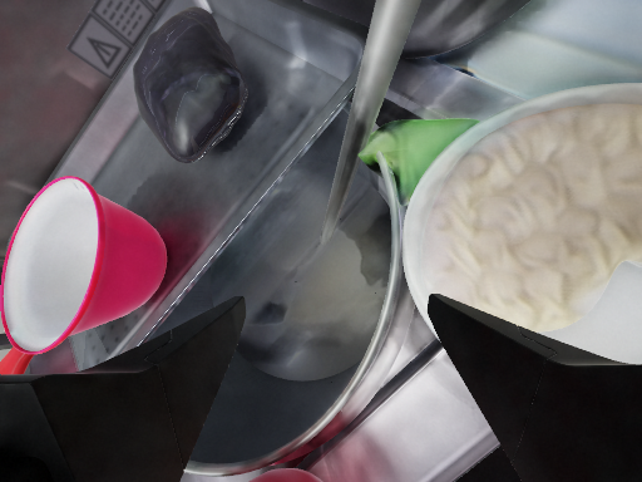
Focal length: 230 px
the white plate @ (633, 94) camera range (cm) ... 18
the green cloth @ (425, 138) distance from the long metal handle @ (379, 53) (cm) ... 10
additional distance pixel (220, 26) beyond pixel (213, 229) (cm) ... 8
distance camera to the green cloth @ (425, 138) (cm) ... 23
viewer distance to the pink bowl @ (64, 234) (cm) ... 31
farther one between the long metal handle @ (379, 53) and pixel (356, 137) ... pixel (356, 137)
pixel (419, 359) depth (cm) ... 24
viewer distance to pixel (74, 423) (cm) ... 4
